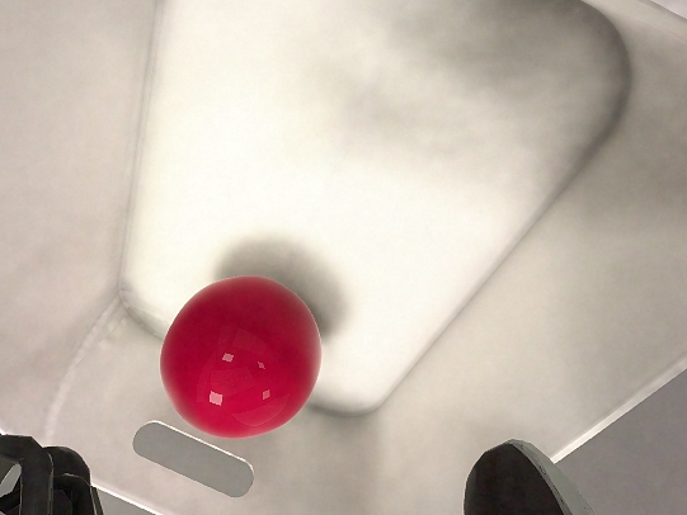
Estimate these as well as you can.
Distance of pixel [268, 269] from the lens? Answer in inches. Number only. 9.9
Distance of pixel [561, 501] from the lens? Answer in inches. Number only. 3.9
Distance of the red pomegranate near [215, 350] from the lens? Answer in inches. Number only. 7.9
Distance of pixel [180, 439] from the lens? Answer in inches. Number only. 14.9
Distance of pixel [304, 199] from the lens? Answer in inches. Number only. 8.7
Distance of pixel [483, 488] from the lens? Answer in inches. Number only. 4.3
